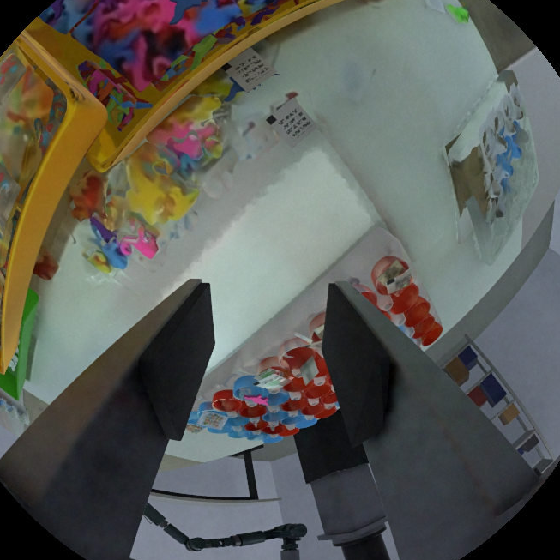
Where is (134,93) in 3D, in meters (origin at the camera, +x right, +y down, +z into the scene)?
(-0.080, -0.103, 0.085)

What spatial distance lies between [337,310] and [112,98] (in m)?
0.140

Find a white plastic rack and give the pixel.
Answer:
(496, 139)

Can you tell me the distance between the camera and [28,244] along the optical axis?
0.222ft

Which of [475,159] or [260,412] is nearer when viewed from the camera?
[475,159]

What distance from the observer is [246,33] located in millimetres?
61

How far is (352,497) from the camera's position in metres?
0.369

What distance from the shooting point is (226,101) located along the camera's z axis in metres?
0.105

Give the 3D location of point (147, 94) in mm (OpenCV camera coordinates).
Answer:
(-73, -101, 88)

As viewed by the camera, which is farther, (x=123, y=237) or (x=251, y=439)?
(x=251, y=439)

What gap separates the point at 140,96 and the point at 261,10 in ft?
0.265

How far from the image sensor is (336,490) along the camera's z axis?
1.273 ft

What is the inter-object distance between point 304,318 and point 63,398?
16.4 centimetres

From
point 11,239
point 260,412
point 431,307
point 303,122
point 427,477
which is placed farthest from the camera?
point 260,412

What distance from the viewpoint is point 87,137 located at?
60 millimetres

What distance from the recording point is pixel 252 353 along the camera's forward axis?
195 millimetres

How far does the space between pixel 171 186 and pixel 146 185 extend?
0.62 inches

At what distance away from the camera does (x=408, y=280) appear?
15.0 cm
